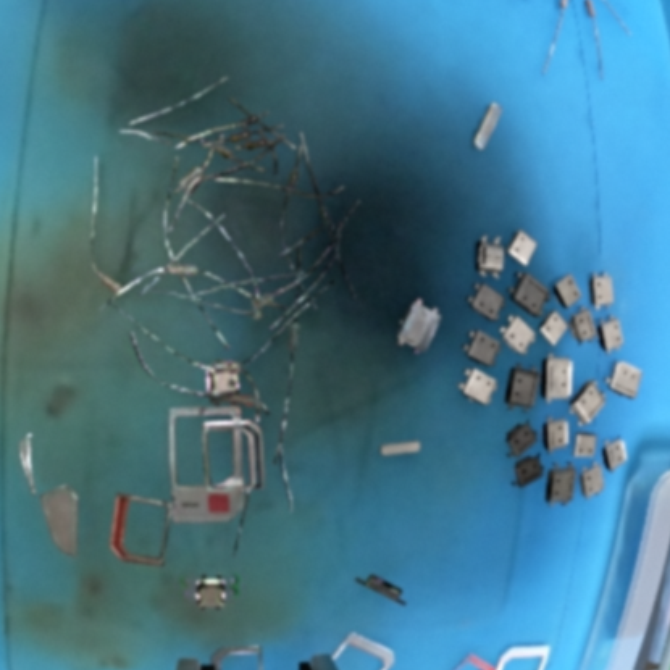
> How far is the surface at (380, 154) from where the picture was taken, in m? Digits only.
0.132
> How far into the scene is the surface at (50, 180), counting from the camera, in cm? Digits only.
11.6
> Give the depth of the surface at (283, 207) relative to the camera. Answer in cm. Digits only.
12.3
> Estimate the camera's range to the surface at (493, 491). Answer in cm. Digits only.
13.8
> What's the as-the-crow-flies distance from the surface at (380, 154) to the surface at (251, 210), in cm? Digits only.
3.2
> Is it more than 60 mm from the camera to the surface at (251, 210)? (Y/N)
Y.
